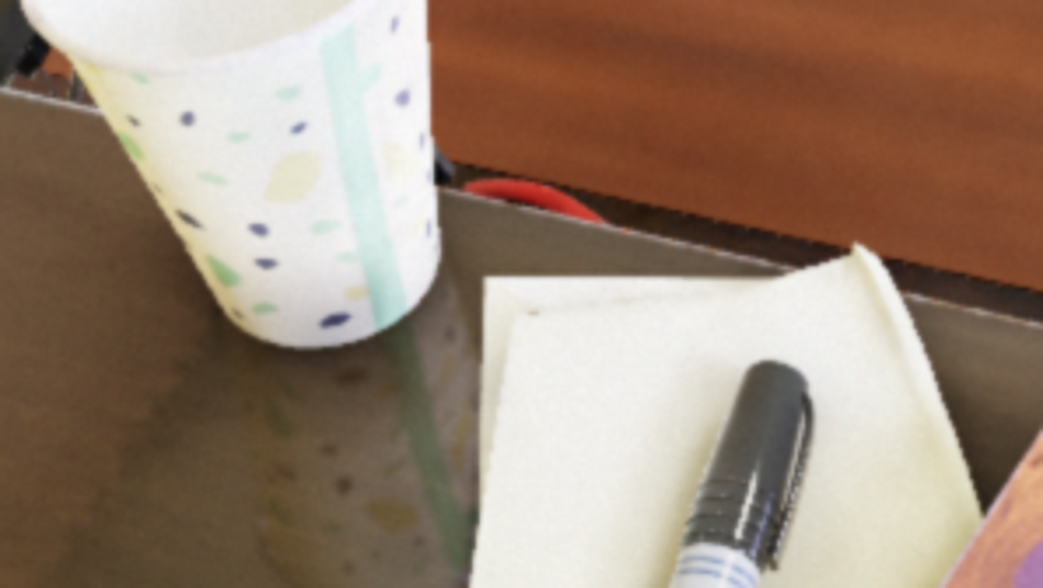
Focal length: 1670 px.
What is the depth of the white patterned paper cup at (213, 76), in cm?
36.6
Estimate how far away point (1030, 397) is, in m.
0.392
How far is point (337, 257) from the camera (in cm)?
39.6
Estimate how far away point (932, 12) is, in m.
0.826
